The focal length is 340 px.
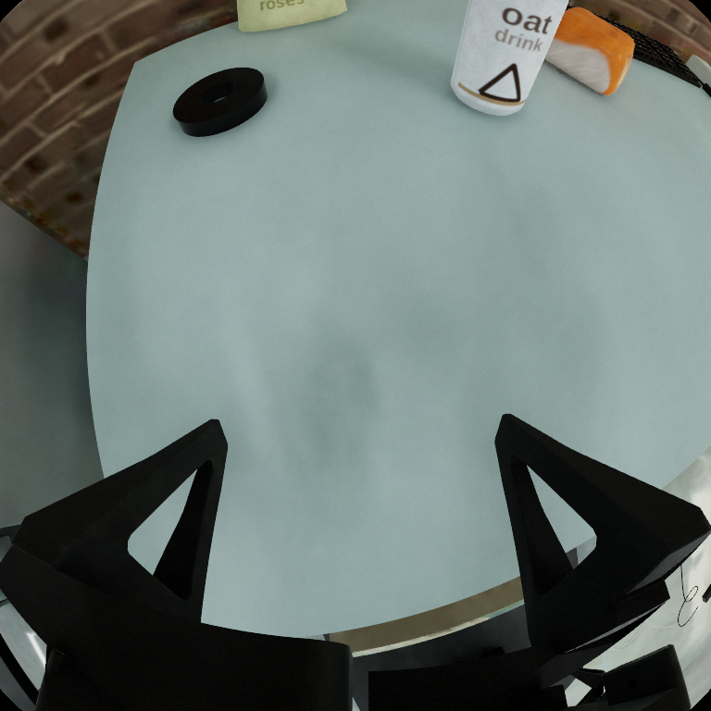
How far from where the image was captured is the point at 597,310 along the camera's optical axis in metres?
0.177

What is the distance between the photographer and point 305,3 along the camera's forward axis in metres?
0.221

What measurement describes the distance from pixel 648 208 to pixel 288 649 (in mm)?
352

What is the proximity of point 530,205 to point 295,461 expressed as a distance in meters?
0.217

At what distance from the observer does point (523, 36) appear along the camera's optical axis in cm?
12.7

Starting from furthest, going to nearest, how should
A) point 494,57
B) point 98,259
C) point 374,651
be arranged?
point 374,651
point 98,259
point 494,57

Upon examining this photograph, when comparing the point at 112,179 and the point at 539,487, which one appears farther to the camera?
the point at 112,179

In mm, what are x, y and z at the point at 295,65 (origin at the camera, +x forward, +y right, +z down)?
(227, -55, -270)

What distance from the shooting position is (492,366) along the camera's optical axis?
0.564ft

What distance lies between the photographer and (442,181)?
195mm

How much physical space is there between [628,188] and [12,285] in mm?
787

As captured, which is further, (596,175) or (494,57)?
(596,175)

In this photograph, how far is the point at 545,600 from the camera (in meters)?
0.067

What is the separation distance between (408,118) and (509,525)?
0.923 ft

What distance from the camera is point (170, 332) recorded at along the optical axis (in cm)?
17.9

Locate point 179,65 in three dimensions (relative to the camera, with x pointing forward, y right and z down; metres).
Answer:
(0.241, -0.199, -0.328)

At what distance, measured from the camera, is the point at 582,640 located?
0.151 feet
